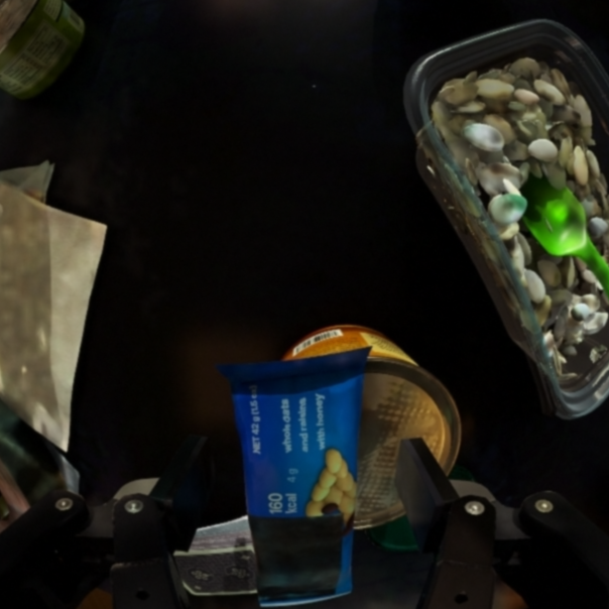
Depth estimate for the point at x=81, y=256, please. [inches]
The camera depth at the point at x=81, y=256 is 6.3 in.
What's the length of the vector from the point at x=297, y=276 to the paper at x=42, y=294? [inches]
The 3D distance between the point at x=297, y=276 and the paper at x=42, y=294 comes to 6.6 in.
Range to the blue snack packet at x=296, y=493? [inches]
The camera sees the blue snack packet at x=296, y=493 at a depth of 4.0 in.
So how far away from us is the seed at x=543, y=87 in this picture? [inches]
The depth of the seed at x=543, y=87 is 4.0 in.
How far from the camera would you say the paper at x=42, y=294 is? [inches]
The picture puts the paper at x=42, y=294 at a depth of 6.3 in.
